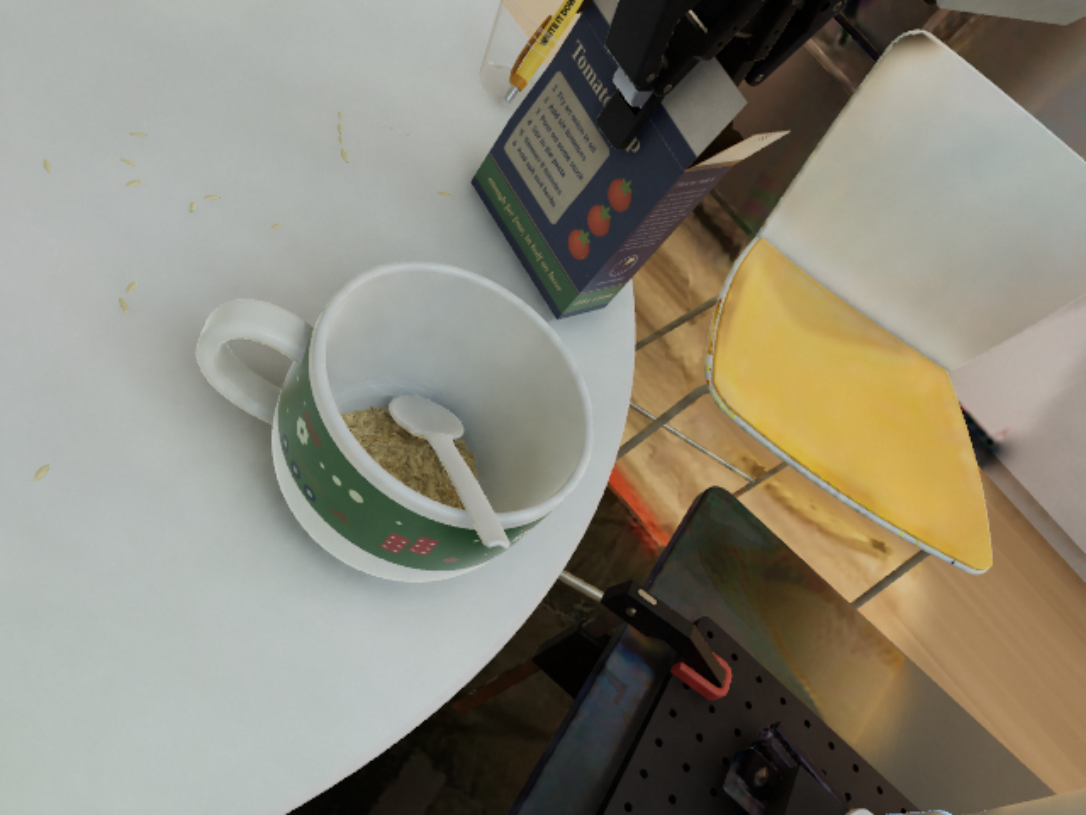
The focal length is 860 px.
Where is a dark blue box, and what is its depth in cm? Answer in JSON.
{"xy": [559, 160], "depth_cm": 47.5}
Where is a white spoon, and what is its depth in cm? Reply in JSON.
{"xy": [442, 438], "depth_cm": 35.7}
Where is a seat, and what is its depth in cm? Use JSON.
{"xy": [935, 275], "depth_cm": 128.3}
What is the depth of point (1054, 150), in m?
1.15
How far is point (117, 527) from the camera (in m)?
0.32
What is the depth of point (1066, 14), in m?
0.35
